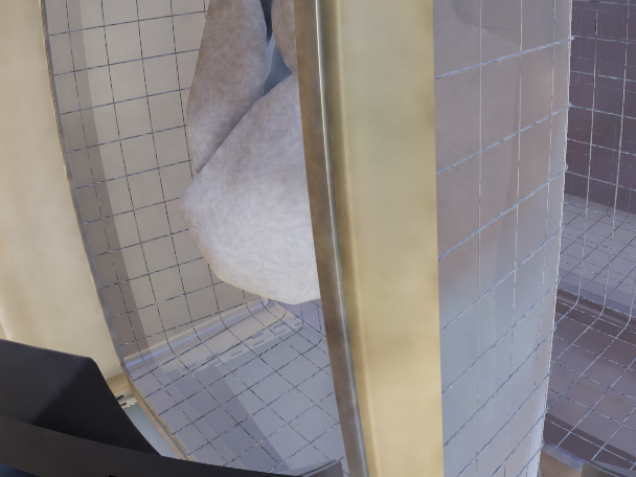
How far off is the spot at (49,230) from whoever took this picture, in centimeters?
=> 57.6 cm
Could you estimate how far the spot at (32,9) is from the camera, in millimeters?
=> 489 mm
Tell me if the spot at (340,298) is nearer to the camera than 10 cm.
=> No
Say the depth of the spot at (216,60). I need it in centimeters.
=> 32.5 cm
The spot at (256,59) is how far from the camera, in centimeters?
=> 31.4 cm
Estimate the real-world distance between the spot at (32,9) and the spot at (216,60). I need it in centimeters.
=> 28.9 cm
